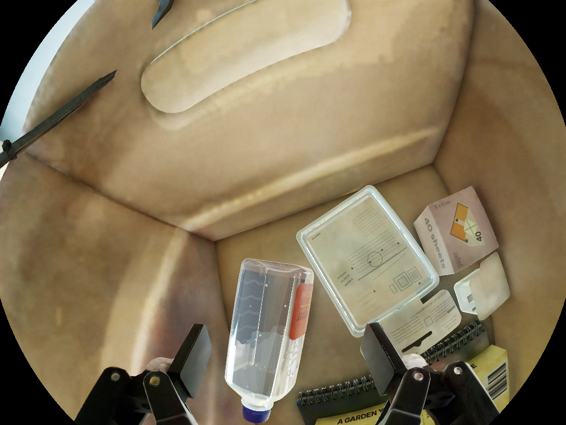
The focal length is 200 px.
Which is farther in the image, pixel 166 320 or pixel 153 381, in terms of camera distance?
pixel 166 320

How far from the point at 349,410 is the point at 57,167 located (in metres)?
0.332

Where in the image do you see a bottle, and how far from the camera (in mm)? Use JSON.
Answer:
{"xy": [279, 322], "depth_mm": 143}

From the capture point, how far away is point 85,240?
0.096 meters

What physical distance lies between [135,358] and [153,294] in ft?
0.196

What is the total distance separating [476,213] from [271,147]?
18.2cm

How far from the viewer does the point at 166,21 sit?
0.156 ft

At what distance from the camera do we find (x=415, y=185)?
0.649 feet

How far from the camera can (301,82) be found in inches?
3.85

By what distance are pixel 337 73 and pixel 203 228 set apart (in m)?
0.204

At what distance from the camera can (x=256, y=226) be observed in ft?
0.817

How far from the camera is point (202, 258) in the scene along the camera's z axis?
228 millimetres

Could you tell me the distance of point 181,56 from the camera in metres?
0.064

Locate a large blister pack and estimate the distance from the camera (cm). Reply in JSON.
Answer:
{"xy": [369, 270], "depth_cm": 17.0}

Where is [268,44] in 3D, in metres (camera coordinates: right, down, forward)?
(-0.006, -0.072, 0.066)

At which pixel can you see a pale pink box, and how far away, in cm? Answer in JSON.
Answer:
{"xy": [464, 238], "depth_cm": 11.9}

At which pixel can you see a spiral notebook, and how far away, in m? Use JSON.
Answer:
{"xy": [346, 402], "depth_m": 0.135}

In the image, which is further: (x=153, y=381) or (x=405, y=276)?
(x=405, y=276)

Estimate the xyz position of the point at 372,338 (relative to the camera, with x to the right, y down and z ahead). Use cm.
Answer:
(4.5, 6.3, 8.2)

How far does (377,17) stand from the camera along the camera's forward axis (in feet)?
0.201

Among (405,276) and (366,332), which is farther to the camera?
(405,276)
